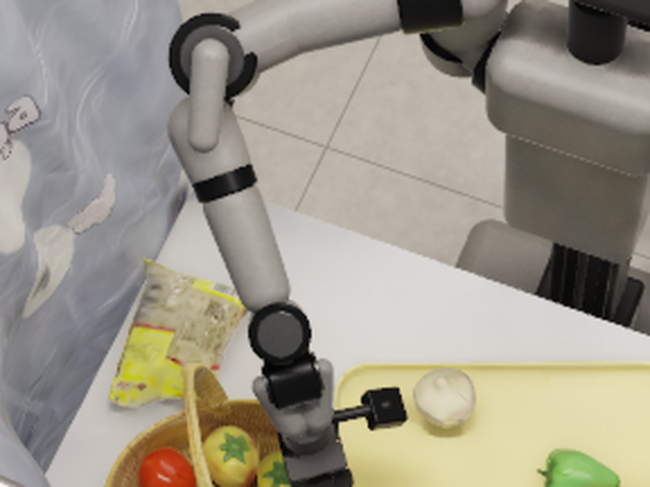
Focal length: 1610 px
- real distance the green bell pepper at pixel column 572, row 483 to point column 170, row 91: 68 cm
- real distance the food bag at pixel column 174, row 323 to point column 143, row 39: 36 cm
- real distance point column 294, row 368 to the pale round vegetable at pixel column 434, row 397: 31 cm
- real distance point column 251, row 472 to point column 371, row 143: 120 cm
